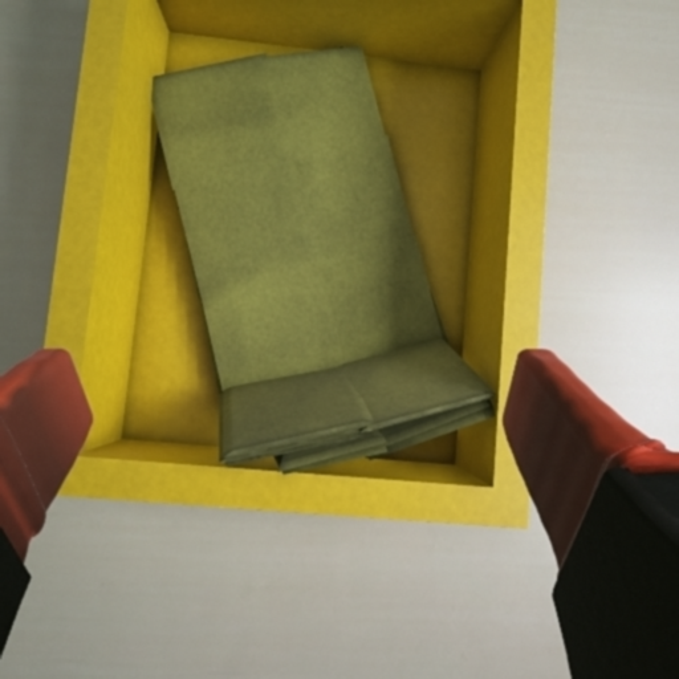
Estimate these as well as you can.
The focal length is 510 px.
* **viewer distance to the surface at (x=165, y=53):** 14.8 inches
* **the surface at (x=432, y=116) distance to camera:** 15.3 inches
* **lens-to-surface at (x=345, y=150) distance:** 14.4 inches
